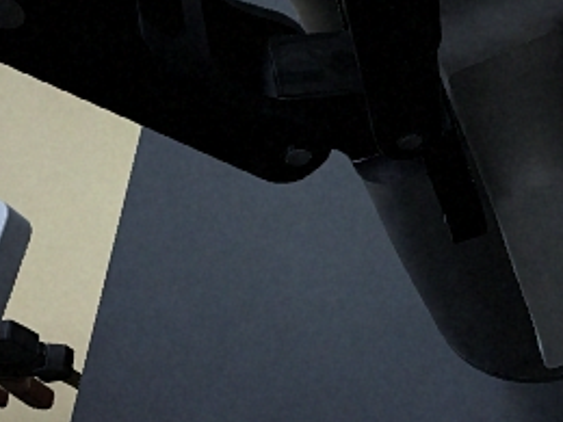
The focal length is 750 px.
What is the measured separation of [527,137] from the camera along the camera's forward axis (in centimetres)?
14.3

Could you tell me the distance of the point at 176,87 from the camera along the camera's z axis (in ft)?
0.35

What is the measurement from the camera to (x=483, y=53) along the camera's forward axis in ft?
0.46

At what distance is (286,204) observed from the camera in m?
0.51

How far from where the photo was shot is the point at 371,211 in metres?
0.48

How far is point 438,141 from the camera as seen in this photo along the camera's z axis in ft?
0.41

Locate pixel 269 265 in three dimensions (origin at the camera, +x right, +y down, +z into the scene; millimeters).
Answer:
(-7, 36, 489)

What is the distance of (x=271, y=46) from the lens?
5.01 inches

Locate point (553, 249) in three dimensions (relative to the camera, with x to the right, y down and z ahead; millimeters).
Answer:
(59, 8, 158)

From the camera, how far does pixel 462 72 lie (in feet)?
0.46

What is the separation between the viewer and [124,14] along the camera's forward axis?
0.312ft

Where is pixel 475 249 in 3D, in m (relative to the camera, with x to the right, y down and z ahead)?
(0.059, 0.012, 0.223)
